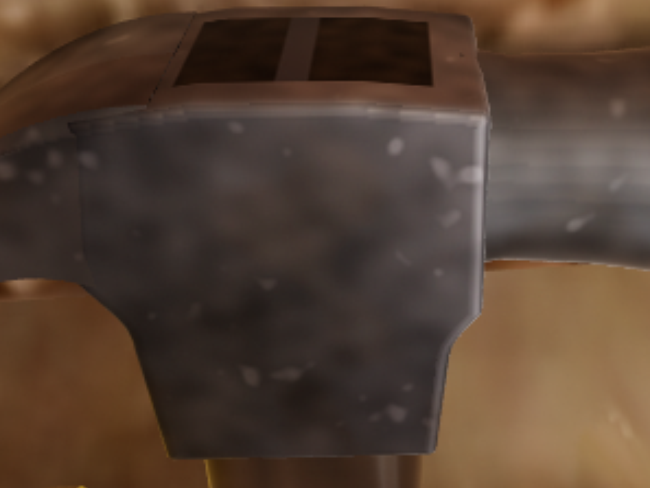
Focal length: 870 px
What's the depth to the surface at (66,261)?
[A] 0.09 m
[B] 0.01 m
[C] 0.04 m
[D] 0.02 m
A
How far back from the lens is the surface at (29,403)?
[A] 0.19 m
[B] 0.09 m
A
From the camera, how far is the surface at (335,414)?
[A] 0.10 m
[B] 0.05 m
A
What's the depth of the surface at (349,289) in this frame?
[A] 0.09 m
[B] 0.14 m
A
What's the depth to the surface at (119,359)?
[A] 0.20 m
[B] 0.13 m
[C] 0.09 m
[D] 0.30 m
A
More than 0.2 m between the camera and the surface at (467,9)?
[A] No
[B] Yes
A
